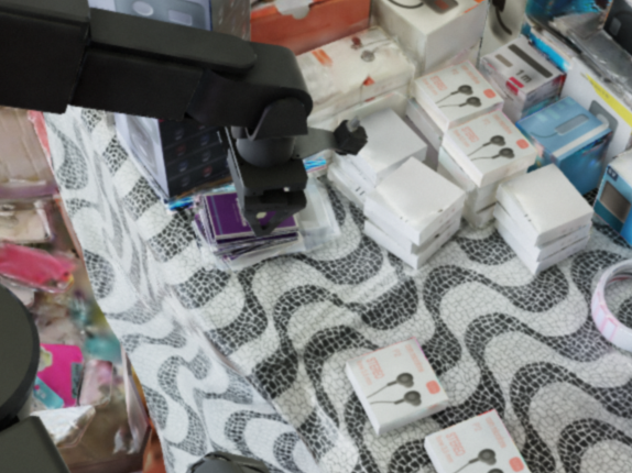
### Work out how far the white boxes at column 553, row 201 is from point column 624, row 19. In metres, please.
0.216

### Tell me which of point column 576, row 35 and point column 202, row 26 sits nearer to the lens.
point column 202, row 26

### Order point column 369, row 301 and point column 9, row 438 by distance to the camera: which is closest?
point column 9, row 438

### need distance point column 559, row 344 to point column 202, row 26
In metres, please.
0.489

